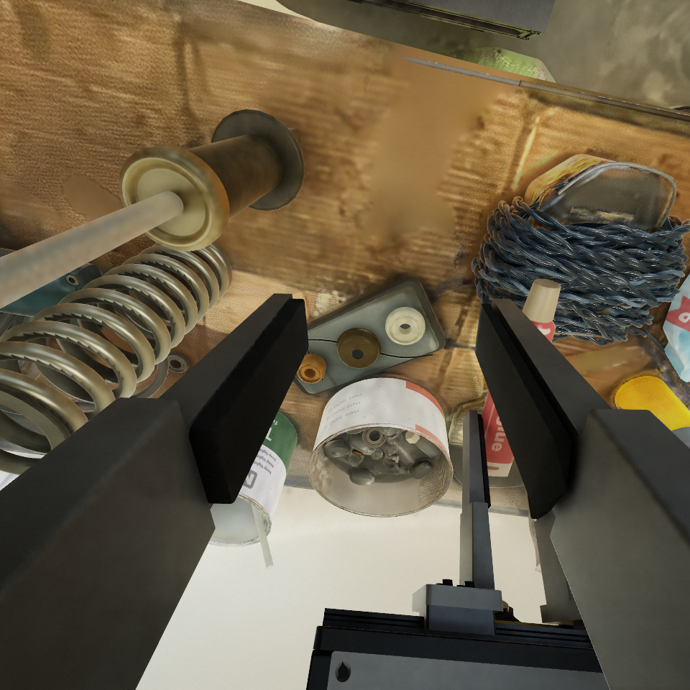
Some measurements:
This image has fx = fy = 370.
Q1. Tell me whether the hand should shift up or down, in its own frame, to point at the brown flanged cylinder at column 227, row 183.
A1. up

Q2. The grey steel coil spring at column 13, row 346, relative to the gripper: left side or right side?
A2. left

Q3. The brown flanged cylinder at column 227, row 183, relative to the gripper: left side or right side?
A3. left

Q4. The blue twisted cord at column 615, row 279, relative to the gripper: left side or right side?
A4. right

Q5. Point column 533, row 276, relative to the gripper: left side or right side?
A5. right

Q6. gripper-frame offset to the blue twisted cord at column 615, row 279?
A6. 5.6 inches to the right, then 1.5 inches down, then 6.3 inches forward

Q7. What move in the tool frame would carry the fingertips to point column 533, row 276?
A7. 3.6 inches to the right, then 1.5 inches down, then 6.5 inches forward

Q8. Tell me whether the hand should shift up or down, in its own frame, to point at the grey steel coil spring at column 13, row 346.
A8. down

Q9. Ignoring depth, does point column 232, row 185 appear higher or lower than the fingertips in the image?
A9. higher

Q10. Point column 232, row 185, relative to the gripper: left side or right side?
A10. left

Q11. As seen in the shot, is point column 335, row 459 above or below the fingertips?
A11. below

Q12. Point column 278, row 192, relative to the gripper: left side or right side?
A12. left

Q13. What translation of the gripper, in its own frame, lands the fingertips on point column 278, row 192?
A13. 3.2 inches to the left, then 0.5 inches up, then 7.5 inches forward

